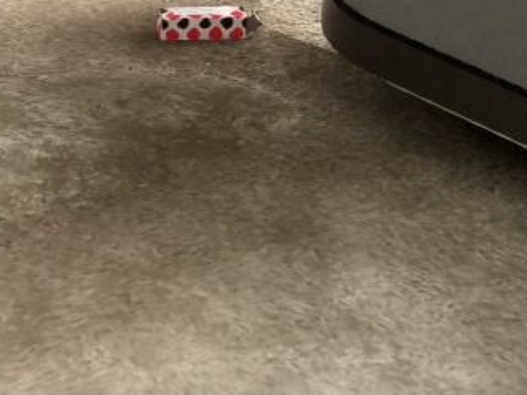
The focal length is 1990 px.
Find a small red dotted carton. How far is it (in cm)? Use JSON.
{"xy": [229, 27], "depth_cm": 190.4}
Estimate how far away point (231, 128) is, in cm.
172.8
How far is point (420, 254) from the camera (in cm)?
153.9
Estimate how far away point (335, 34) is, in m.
1.734
